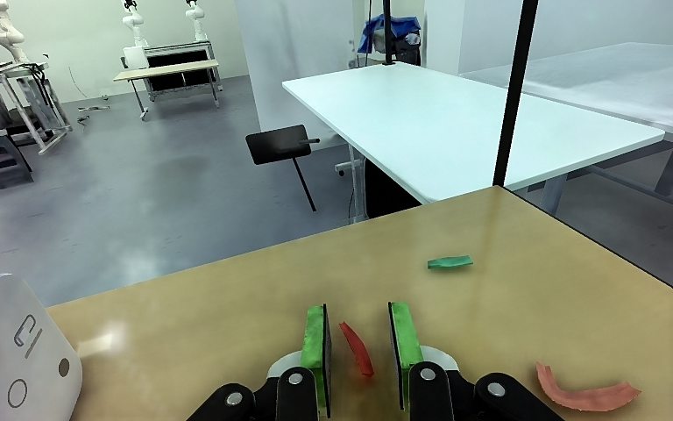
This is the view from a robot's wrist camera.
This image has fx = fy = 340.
Query: Quick one: depth of the small red scrap near (353,340), in cm? Tell me briefly.
Result: 15.8 centimeters from the camera.
Query: Guess how far the pinkish-red scrap near (598,397) is from the lens. Answer in cm. Answer in a sentence.
Result: The pinkish-red scrap near (598,397) sits about 12.8 centimeters away.
Query: distance from camera to point (651,107), in cm? Answer in a sentence.
Result: I'd say 108.4 centimeters.
Query: Now find how far the pinkish-red scrap near (598,397) is from the small red scrap near (353,340). Answer in cm. Tell me briefly.
Result: About 9.5 centimeters apart.
Query: Between point (478,60) and point (130,377), which is further from where the shot was taken? Answer in a sentence.
Result: Point (478,60) is farther.
Query: From the camera's point of view, is the green scrap near (444,261) or point (427,113) farther away? Tell me briefly.
Result: Point (427,113).
Query: What's the depth to point (669,288), in cm? Tell me briefly.
Result: 17.2 centimeters or so.
